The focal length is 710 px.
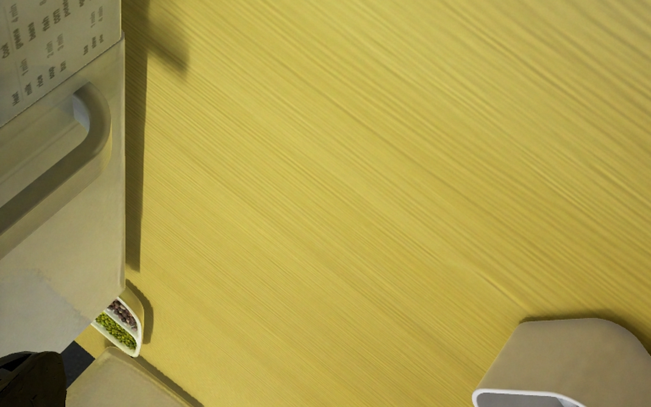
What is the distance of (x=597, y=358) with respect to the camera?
305 millimetres

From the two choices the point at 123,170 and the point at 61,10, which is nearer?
the point at 61,10

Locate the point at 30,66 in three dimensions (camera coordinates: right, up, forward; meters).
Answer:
(-0.129, 0.060, 0.314)

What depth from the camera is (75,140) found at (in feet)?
1.29

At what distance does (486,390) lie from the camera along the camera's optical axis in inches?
13.01

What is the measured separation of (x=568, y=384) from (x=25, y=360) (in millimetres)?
250

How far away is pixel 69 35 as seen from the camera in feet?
1.06

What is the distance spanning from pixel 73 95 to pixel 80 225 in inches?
5.53

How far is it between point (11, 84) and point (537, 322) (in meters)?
0.27

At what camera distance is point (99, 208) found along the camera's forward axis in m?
0.48

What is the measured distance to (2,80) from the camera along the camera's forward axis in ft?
0.99

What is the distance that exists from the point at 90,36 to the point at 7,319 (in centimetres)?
23.0

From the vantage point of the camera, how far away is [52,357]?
106 millimetres

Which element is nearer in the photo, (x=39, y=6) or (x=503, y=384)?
(x=39, y=6)

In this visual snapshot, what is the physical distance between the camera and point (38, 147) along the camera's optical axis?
0.36 metres

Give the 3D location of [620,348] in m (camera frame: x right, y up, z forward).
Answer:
(0.127, -0.063, 0.308)

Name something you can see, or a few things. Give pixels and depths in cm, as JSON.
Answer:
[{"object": "white divided plate", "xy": [136, 304], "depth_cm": 71.1}]

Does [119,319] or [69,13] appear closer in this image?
[69,13]
